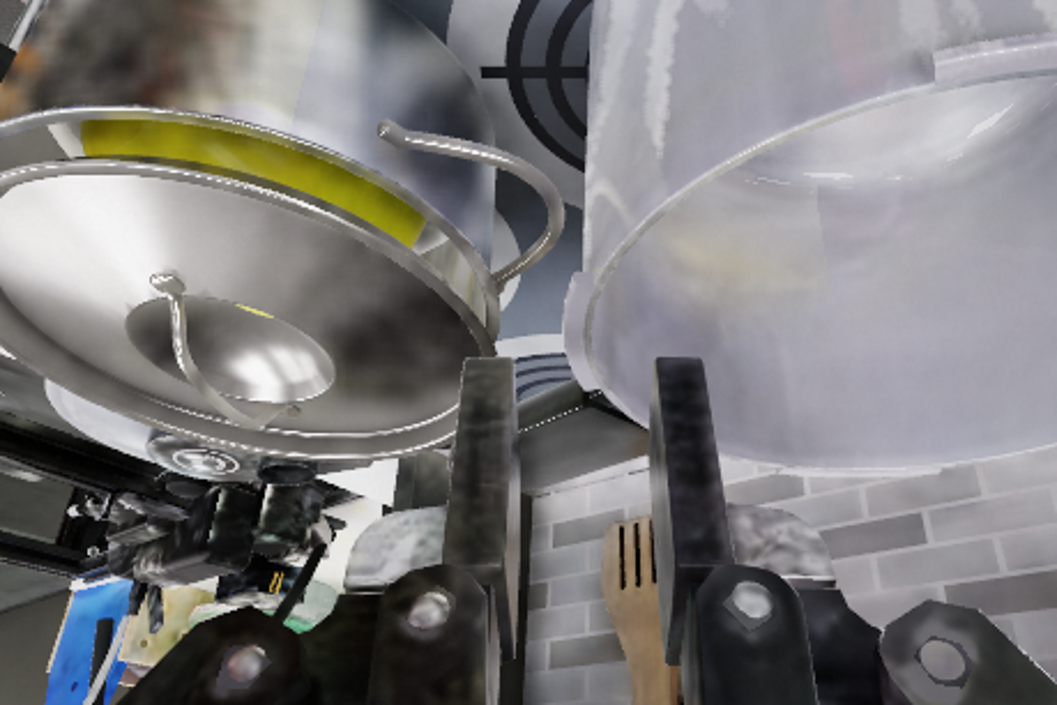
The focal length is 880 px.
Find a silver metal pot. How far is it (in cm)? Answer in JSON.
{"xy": [263, 12], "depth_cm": 16.9}
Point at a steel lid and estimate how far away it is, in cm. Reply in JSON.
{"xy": [67, 263], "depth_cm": 17.9}
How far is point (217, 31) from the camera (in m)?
0.164
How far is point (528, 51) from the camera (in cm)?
20.7
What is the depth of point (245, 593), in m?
0.535
